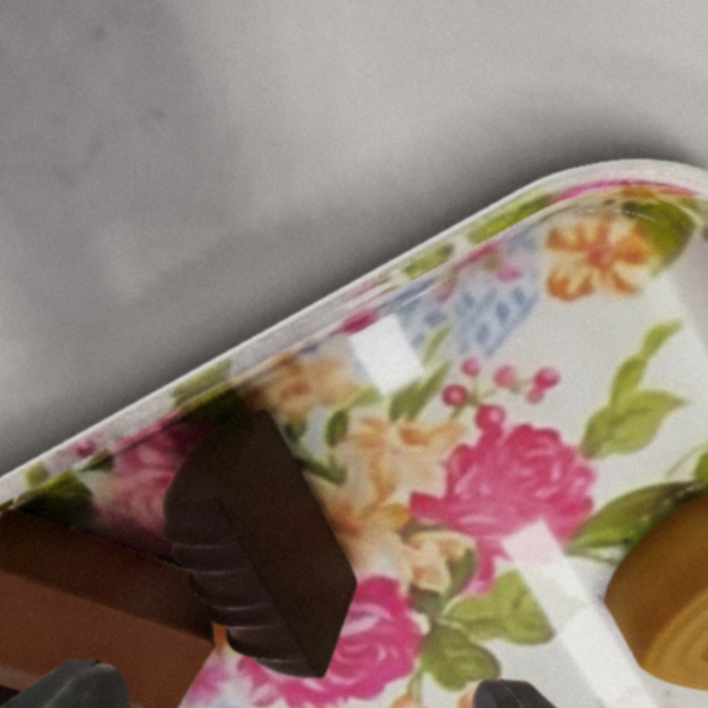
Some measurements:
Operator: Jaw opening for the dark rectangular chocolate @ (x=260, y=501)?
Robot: 0.023 m wide.
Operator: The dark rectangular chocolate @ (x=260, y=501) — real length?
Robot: It's about 0.037 m long.
